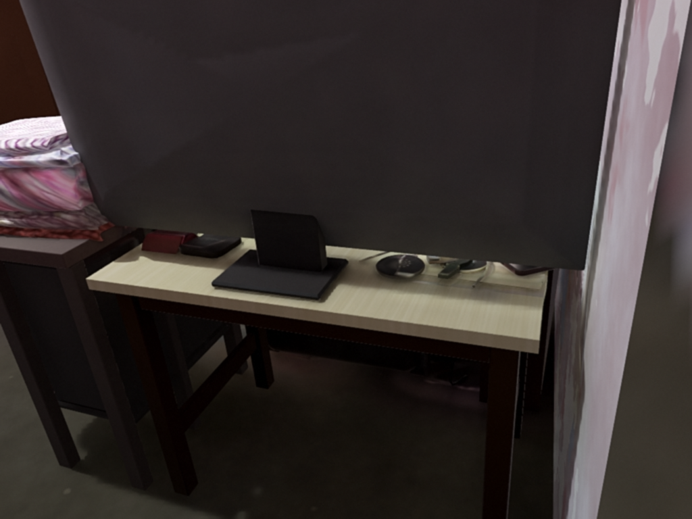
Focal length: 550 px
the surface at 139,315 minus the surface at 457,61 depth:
0.361 metres
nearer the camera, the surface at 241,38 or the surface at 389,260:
the surface at 241,38
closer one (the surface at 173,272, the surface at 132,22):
the surface at 132,22
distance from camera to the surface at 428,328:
0.779 metres
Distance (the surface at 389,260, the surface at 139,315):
0.481 metres
